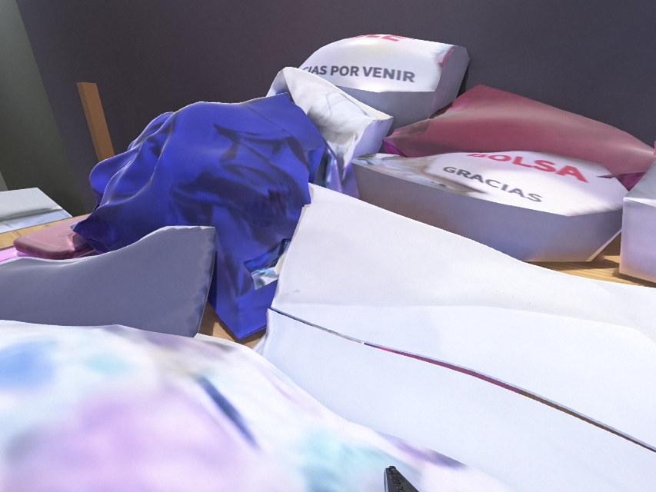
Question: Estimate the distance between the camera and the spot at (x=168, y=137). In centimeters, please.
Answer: 24.4 cm

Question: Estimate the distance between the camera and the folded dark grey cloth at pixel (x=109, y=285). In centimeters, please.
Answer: 16.0 cm

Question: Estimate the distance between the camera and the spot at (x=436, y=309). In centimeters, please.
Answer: 18.4 cm

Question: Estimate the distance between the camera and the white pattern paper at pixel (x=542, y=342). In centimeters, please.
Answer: 17.0 cm

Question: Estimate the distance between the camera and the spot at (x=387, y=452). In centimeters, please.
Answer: 10.1 cm

